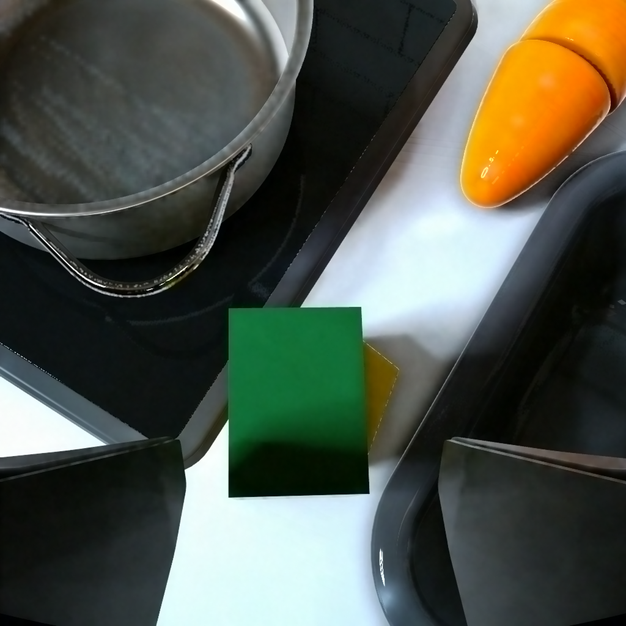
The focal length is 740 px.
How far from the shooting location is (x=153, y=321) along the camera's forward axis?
222 millimetres

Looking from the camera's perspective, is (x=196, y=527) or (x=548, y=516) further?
(x=196, y=527)

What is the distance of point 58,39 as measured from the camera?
24.5cm

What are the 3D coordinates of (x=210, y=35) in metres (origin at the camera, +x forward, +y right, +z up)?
(0.247, -0.034, 0.092)

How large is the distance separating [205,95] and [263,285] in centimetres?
6.7

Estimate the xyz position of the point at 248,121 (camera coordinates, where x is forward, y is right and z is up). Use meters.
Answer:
(0.239, -0.021, 0.061)

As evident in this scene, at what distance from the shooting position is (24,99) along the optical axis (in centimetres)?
23.9

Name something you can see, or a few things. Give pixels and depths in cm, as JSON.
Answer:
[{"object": "green block", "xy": [279, 369], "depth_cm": 14.3}, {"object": "carrot", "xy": [530, 84], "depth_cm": 21.4}]

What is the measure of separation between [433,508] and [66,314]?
0.126 meters

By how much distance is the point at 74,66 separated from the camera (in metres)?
0.243

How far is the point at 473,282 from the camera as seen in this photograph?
23.2 centimetres

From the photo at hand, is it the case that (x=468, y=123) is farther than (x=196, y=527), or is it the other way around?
(x=468, y=123)

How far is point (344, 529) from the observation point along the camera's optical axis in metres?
0.211

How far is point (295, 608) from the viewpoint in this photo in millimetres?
205

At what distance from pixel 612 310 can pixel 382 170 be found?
0.117 metres

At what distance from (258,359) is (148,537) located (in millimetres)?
48

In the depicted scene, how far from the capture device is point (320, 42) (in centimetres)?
24.9
